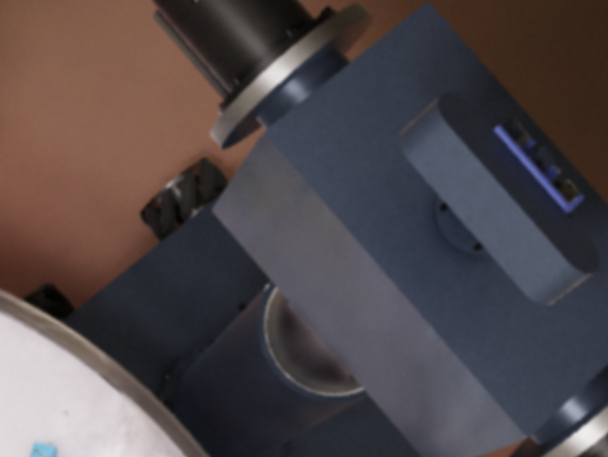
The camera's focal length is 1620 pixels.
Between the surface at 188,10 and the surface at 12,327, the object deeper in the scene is the surface at 12,327.
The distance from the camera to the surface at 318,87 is 1.31 meters.
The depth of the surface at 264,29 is 1.31 meters.
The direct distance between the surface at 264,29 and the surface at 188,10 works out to 0.07 meters.
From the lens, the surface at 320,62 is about 1.32 meters away.
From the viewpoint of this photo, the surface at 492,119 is 1.28 meters away.
